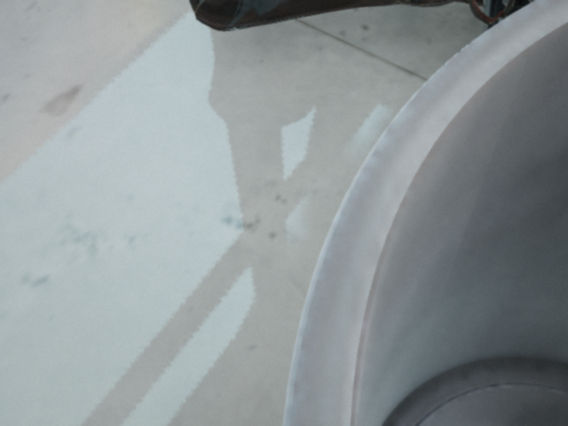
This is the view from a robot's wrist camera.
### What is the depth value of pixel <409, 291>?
6.5 inches

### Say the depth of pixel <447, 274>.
7.7 inches

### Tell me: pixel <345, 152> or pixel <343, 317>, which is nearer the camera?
Pixel <343, 317>

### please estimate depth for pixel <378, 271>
3.8 inches

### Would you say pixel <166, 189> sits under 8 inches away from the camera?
No

